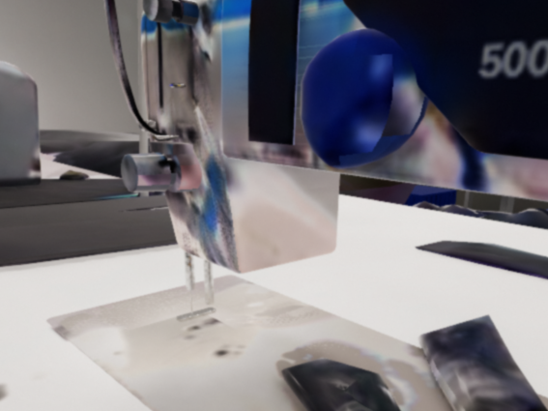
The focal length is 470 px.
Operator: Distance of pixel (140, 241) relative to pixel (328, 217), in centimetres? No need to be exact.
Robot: That's roughly 33 cm.
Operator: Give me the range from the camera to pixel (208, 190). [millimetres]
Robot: I'd estimate 293 mm.
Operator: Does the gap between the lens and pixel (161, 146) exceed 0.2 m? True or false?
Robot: True
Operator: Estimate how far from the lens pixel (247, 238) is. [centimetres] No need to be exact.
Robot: Estimated at 29 cm.
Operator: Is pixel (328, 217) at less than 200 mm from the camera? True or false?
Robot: False
